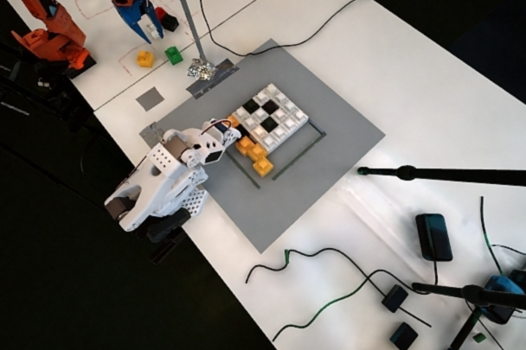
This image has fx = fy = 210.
<question>how big is the power supply located at (435, 245) lengthwise
(Unit: cm)</question>
<answer>9.0</answer>
<question>Could you estimate how far the tripod located at (513, 176) is from the camera? (Unit: cm)</question>
<answer>20.0</answer>
